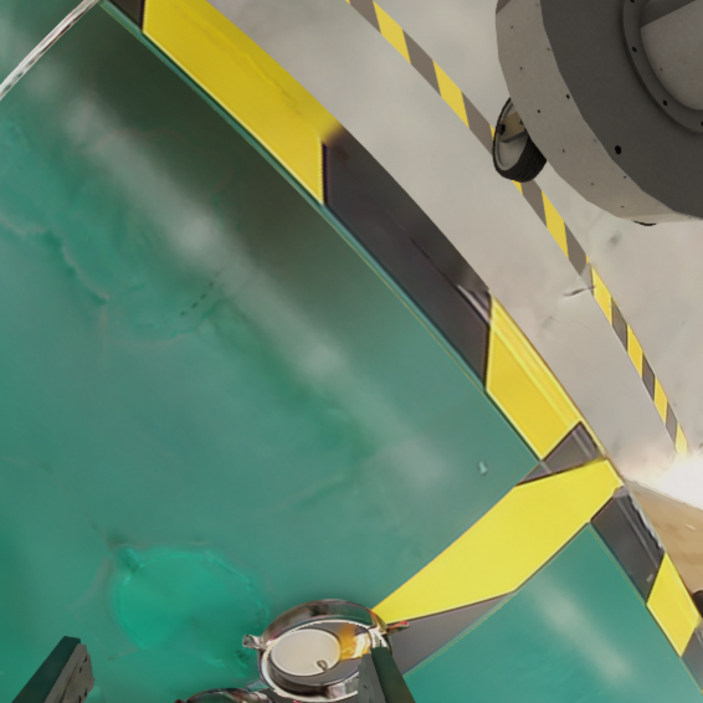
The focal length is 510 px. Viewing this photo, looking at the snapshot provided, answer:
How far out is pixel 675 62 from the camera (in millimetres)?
528

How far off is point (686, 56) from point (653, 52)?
0.192ft

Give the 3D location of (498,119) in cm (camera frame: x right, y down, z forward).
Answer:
(29.1, -42.6, 86.7)

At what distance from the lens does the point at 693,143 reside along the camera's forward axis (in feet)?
2.011

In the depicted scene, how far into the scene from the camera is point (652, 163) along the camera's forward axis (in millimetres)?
605

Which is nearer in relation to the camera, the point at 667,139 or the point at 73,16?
the point at 73,16

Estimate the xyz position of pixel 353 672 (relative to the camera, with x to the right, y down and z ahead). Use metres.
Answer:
(0.005, 0.121, 0.167)

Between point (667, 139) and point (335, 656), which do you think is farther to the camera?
point (667, 139)

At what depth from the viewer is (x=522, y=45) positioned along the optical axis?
606mm

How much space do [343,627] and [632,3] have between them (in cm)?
83.1

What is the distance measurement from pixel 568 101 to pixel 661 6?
0.226 m

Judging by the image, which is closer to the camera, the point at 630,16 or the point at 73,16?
the point at 73,16

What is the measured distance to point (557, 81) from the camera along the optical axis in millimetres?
572

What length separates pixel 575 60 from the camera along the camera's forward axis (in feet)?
1.838

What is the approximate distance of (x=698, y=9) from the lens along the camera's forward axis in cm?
44.3

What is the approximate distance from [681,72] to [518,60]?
0.244m

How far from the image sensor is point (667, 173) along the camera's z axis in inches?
24.08

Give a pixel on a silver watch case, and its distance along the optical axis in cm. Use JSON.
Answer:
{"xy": [317, 667], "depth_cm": 16.4}
